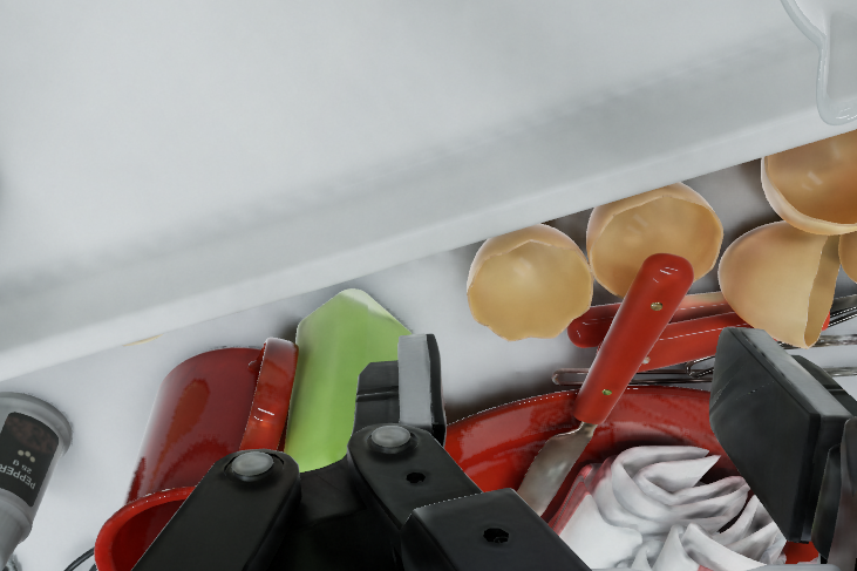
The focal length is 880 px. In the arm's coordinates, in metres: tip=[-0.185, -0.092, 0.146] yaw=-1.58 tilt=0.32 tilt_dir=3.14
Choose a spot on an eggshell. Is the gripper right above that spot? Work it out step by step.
Eggshell: at (511, 266)
Going straight down, the gripper lands at: (496, 58)
Offset right in the image: about 0.011 m
Offset up in the image: about -0.083 m
Image right, in the arm's axes = (cos(yaw), sin(yaw)) = (cos(-1.58), sin(-1.58)) = (-0.009, -1.000)
Image up, in the arm's axes = (-sin(yaw), cos(yaw)) = (1.000, -0.009)
Move = offset right * image right + offset up * image up = 0.011 * (-0.009, -1.000) + (-0.083) * (1.000, -0.009) = (-0.083, -0.010) m
Goal = tip + move = (-0.185, -0.092) + (-0.083, -0.010) = (-0.268, -0.102) m
Distance to move = sqrt((-0.083)^2 + (-0.010)^2) = 0.084 m
Lined up (within 0.02 m)? 0.084 >= 0.02, so no
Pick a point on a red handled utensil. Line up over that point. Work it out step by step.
Red handled utensil: at (660, 273)
Going straight down, the gripper lands at: (496, 58)
Offset right in the image: about 0.051 m
Offset up in the image: about -0.054 m
Image right, in the arm's axes = (cos(yaw), sin(yaw)) = (cos(-1.58), sin(-1.58)) = (-0.009, -1.000)
Image up, in the arm's axes = (-sin(yaw), cos(yaw)) = (1.000, -0.009)
Move = offset right * image right + offset up * image up = 0.051 * (-0.009, -1.000) + (-0.054) * (1.000, -0.009) = (-0.054, -0.051) m
Goal = tip + move = (-0.185, -0.092) + (-0.054, -0.051) = (-0.239, -0.143) m
Distance to move = sqrt((-0.054)^2 + (-0.051)^2) = 0.074 m
Lined up before the move (within 0.02 m)? 0.074 >= 0.02, so no
